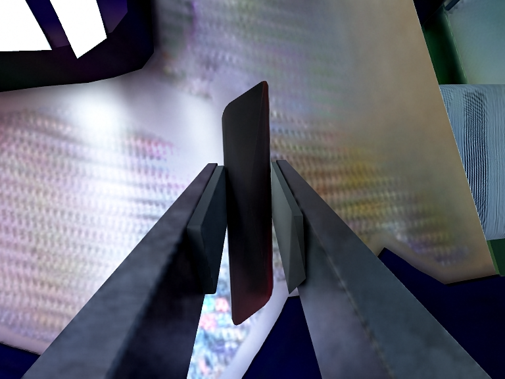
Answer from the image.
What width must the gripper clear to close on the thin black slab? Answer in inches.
0.7 in

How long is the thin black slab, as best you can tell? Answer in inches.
3.7 in

